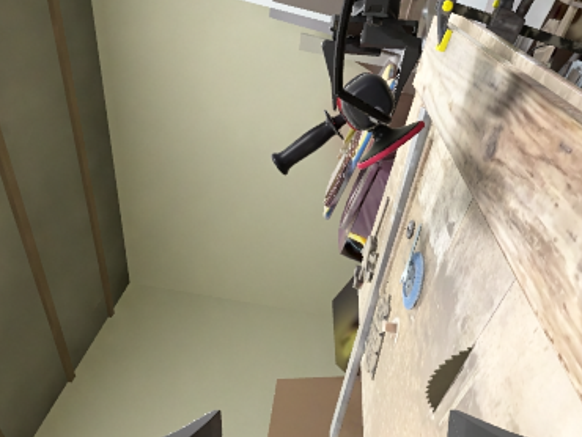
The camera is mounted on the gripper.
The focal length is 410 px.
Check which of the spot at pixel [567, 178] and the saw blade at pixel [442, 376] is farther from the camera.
The saw blade at pixel [442, 376].

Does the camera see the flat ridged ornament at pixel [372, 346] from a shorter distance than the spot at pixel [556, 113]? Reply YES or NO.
NO.

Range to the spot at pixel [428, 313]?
65.7 cm.

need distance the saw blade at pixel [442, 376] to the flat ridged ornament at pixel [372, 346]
47.2 cm.

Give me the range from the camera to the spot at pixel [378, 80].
41.1 cm.

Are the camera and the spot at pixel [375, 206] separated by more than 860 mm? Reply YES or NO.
YES.

